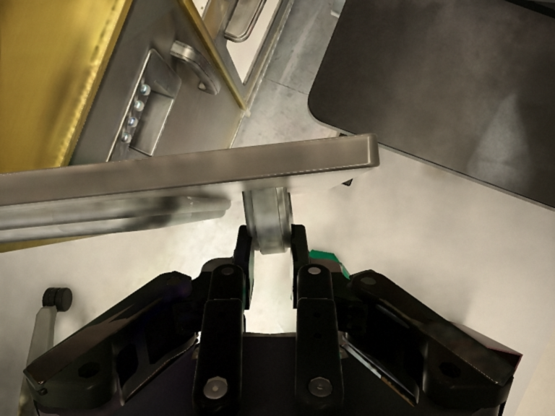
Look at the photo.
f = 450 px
> How far off is point (251, 316) from the door at (189, 196)?
(a) 971 mm
(b) 1951 mm
(c) 3921 mm
(a)
> distance from camera to the door at (189, 196)?
(a) 62 mm
(b) 108 mm
(c) 327 mm
(d) 188 mm
(d)
> How far does the camera sit from the black cylinder at (57, 304)?
(a) 4572 mm
(b) 2219 mm
(c) 1076 mm
(c)
> Is point (211, 316) further away from the camera than point (251, 316)?
(a) No
(b) Yes
(a)
> how far past point (429, 58) is point (522, 287), depth-wise
(a) 2860 mm
(b) 694 mm
(c) 1409 mm
(d) 5808 mm
(b)
> For this image, determine the depth of point (76, 341).
(a) 129 mm
(b) 204 mm
(c) 322 mm
(a)
> Length of the straight line joining the black cylinder at (57, 304) and point (211, 316)?
(a) 1528 mm
(b) 1089 mm
(c) 3004 mm
(d) 2142 mm
(b)
